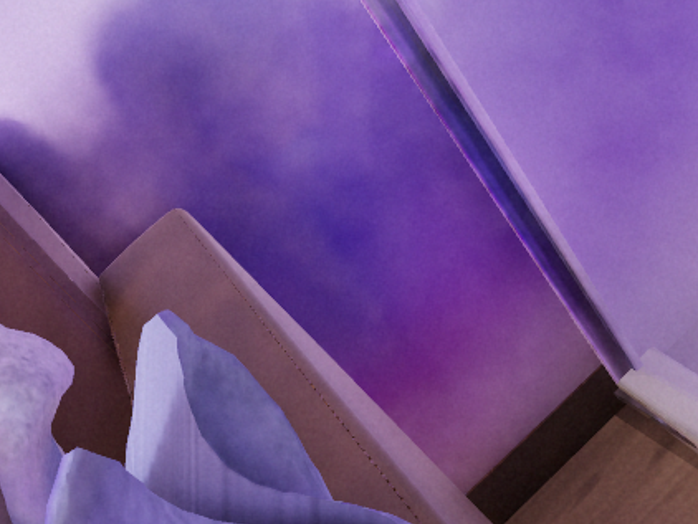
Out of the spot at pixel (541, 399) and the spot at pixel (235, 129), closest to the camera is the spot at pixel (235, 129).
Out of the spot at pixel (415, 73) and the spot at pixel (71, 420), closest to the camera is the spot at pixel (71, 420).
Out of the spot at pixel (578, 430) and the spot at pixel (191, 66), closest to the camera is the spot at pixel (191, 66).
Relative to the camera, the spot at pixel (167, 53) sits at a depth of 70.2cm.
